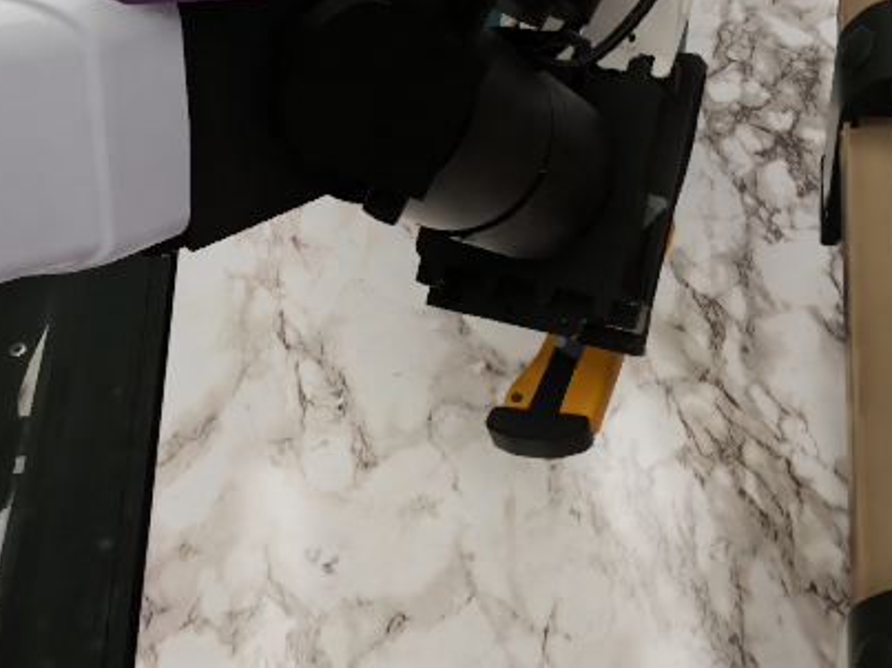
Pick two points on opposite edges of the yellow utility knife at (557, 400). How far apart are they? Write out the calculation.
Real span ≈ 3.6 cm
Endpoints: (513, 383), (603, 418)
Span in pixels = √((603 - 513)² + (418 - 383)²) = 97 px
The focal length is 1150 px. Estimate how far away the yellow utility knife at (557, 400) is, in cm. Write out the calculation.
Depth = focal length × real span / span in pixels = 1150 × 3.6 / 97 = 42.7 cm
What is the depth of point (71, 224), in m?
0.199
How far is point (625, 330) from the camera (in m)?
0.374
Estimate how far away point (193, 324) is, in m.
0.677
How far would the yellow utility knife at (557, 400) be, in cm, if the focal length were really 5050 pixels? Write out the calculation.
Depth = focal length × real span / span in pixels = 5050 × 3.6 / 97 = 187.4 cm
